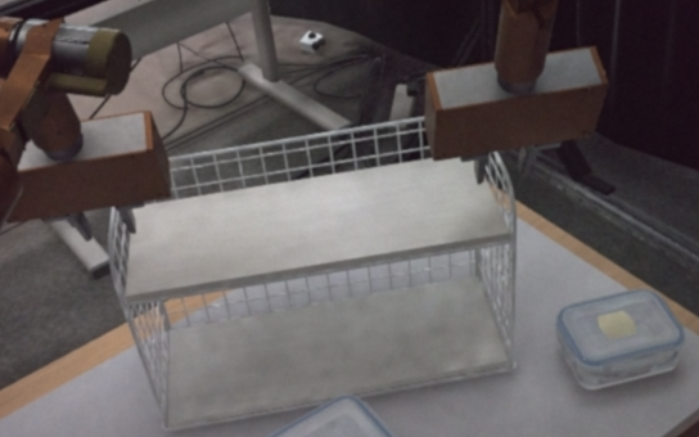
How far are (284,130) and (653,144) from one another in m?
0.935

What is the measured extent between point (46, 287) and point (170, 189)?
140.5cm

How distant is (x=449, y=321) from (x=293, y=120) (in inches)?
61.11

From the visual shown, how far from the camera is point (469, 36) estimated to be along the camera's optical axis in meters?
2.284

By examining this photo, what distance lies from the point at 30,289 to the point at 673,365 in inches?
61.33

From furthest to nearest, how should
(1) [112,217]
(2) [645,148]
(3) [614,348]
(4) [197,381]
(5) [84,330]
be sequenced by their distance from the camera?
1. (2) [645,148]
2. (5) [84,330]
3. (4) [197,381]
4. (3) [614,348]
5. (1) [112,217]

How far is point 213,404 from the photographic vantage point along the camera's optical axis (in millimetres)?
1098

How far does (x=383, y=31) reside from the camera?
2.628m

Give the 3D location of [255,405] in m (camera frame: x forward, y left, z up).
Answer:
(1.091, 0.105, -0.207)

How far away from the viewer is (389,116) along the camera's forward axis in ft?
8.550

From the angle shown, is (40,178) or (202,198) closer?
(40,178)

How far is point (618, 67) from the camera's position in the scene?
222.8cm

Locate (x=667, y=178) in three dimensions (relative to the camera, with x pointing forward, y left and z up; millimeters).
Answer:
(2289, -739, 94)

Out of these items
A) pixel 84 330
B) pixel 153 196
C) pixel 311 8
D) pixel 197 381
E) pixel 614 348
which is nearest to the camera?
pixel 153 196

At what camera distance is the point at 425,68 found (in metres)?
2.774

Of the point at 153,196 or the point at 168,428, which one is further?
the point at 168,428

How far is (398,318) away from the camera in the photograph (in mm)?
1173

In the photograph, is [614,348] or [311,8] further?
[311,8]

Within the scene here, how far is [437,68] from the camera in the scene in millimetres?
2768

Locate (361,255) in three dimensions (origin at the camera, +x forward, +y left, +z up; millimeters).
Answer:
(984, -12, -37)

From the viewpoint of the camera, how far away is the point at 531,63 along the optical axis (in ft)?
2.705

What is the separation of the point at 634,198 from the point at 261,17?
1071 mm

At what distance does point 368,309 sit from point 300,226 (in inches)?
8.03
